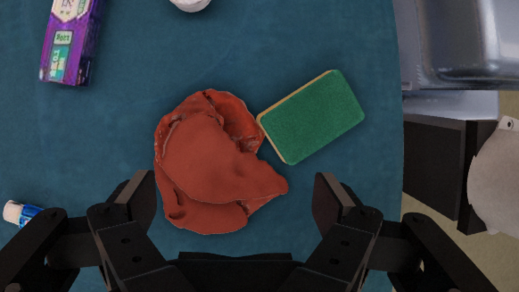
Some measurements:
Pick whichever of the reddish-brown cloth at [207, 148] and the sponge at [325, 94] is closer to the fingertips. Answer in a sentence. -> That's the reddish-brown cloth.
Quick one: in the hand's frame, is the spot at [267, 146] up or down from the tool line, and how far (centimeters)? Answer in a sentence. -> For the arm to point straight at the spot at [267, 146], its up/down shift in the tool frame is 5.2 centimetres down.
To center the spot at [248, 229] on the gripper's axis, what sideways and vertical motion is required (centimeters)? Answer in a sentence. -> You'd move 1.9 centimetres to the right and 15.9 centimetres down.
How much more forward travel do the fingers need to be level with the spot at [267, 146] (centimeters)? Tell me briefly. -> 23.9 centimetres.
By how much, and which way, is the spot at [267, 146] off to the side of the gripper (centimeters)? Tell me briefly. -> Approximately 3.9 centimetres to the right.
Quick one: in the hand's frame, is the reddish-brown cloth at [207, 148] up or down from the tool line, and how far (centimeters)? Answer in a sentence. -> Move the gripper 4.1 centimetres down.
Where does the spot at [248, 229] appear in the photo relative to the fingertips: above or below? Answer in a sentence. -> The spot at [248, 229] appears below the fingertips in the photo.
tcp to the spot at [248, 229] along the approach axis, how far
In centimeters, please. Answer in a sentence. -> The spot at [248, 229] is 22.3 centimetres ahead.
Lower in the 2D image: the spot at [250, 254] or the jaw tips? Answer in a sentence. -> The spot at [250, 254] is lower in the 2D image.
